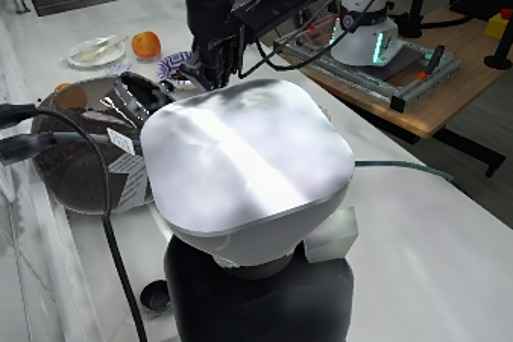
Operator: How wide does the hopper lid at (201, 164) measure? A rough figure will do.
Robot: 5 inches
Operator: depth check: the black coffee grinder at (270, 278) vs the white plate at (117, 52), which is farther
Robot: the white plate
Operator: Now find how far the hopper lid at (201, 164) is from the black coffee grinder at (270, 278). A rough figure will do.
Robot: 5 inches
